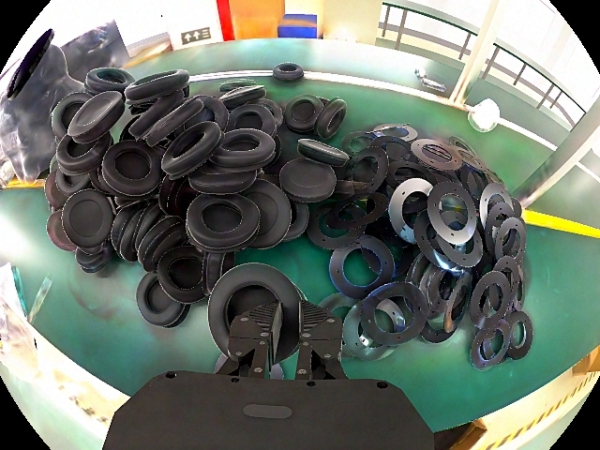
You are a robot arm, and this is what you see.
### whether the dark grey flat ring at pixel (491, 244) is farther from the viewer than the black ring at pixel (331, 112)
Reply YES or NO.
NO.

### Tell me if the black ear cushion at pixel (192, 143) is farther away than the spot at pixel (367, 104). Reply YES or NO.
NO.

### How far does the spot at pixel (159, 288) lie from the point of view of this shot in millimeters?
317 mm.

### Tell me the distance from the viewpoint to the spot at pixel (262, 44). [millimeters]
734 mm.

### Depth of the spot at pixel (182, 317) from the viewer in millimeters?
302 mm.

### What depth does the camera see the spot at pixel (163, 233) at in millimeters?
276 mm.

### Distance of the spot at pixel (114, 172) from the lens in millimeters?
222 mm.

